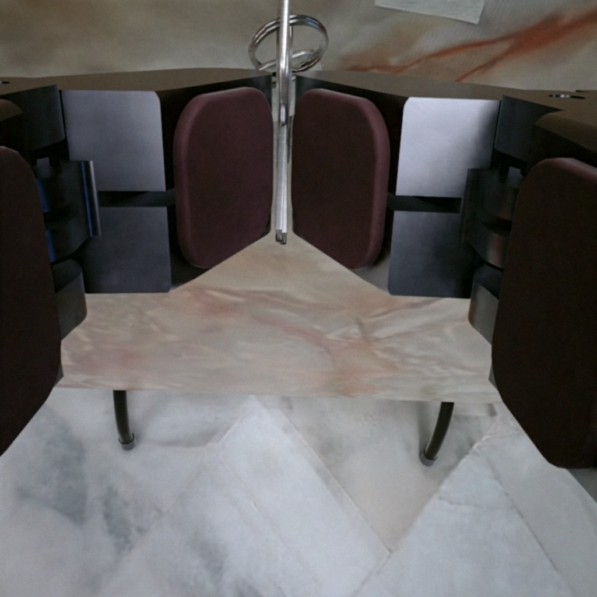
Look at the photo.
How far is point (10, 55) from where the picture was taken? around 22.8 cm
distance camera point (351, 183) around 10.7 cm
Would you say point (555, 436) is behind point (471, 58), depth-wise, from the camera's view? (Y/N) N
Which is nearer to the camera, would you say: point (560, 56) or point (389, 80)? point (389, 80)
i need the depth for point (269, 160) around 12.4 cm
